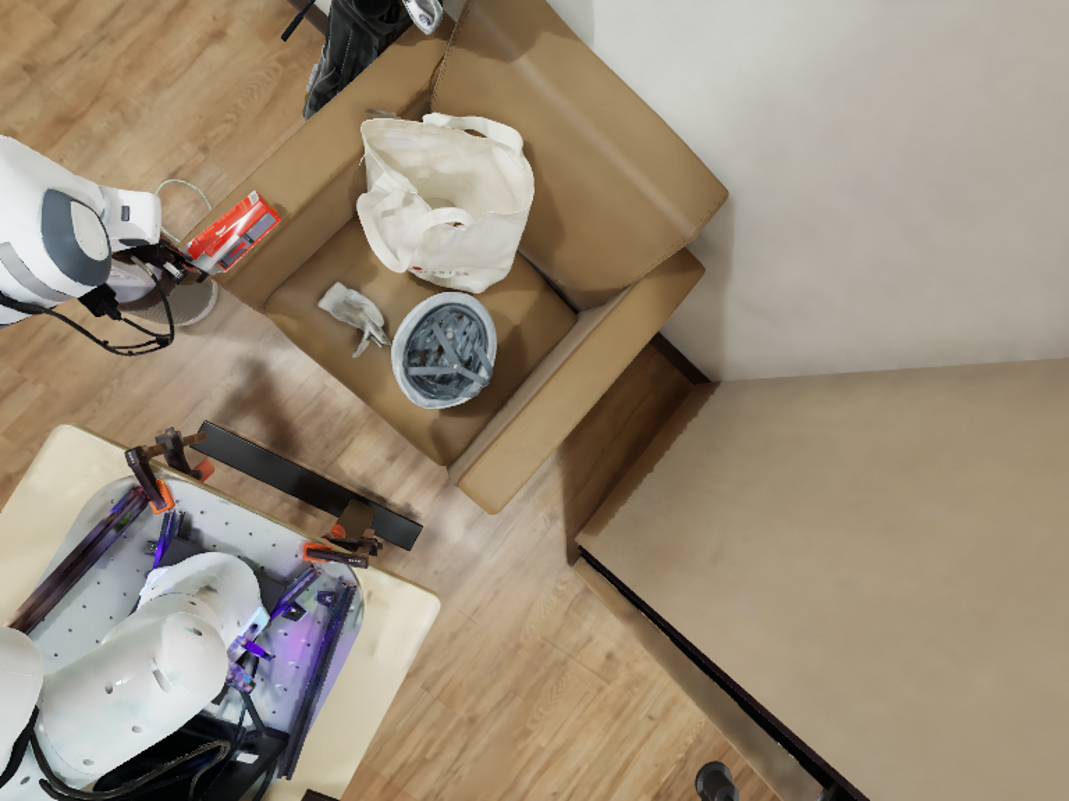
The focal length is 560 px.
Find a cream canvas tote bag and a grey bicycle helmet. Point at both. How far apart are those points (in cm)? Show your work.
Cream canvas tote bag: pixel (471, 174), depth ≈ 115.4 cm
Grey bicycle helmet: pixel (437, 380), depth ≈ 124.6 cm
Difference across the image ≈ 43.0 cm
Depth difference = 124.6 − 115.4 = 9.2 cm
Distance = √(difference across the image² + depth difference²) = √(43.0² + 9.2²) = 44.0 cm
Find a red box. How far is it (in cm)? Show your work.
Position in the image: (251, 230)
Edges: (208, 255), (267, 201)
Span in the image = √((267 − 208)² + (255 − 201)²) = 80 px
Physical span ≈ 13.2 cm
Depth = focal length × physical span ÷ span in the image = 560 × 13.2 ÷ 80 = 92.4 cm
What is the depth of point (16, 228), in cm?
59.7
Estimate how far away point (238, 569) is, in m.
0.862
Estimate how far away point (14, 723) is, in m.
0.432
